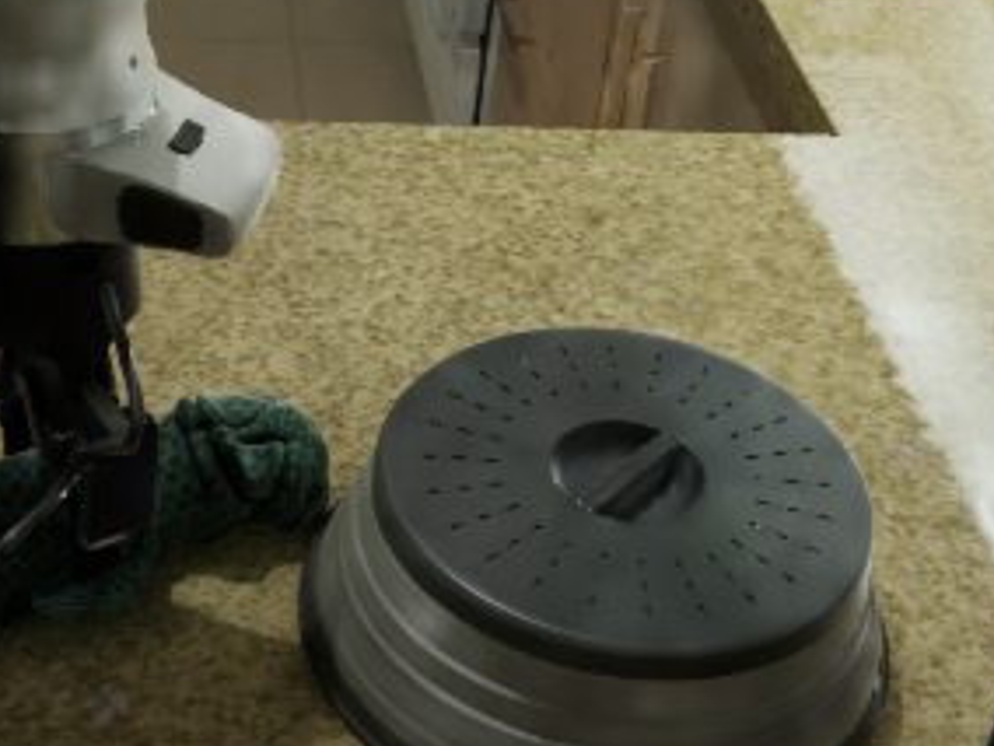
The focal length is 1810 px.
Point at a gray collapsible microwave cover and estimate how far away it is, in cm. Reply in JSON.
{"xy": [652, 604], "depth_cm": 69.8}
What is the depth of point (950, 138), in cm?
121.8
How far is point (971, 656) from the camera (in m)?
0.817
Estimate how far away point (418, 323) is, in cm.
97.1
